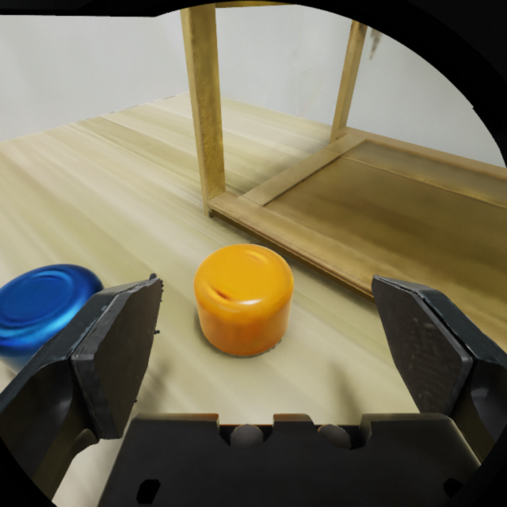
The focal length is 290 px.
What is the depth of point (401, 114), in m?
0.35
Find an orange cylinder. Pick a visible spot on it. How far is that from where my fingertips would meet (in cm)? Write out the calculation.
Where the fingertips would meet: at (264, 281), depth ≈ 11.3 cm
Orange cylinder: at (221, 337), depth ≈ 14.4 cm
Ahead = object depth - fingertip depth = 14.4 - 11.3 = 3.1 cm
Right of the fingertips ≈ -2.0 cm
Down from the fingertips ≈ 3.0 cm
Total distance = √(ahead² + right² + down²) = √(3.1² + (-2.0)² + 3.0²) = 4.8 cm
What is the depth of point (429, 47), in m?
0.01
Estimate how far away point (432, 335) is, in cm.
7.1
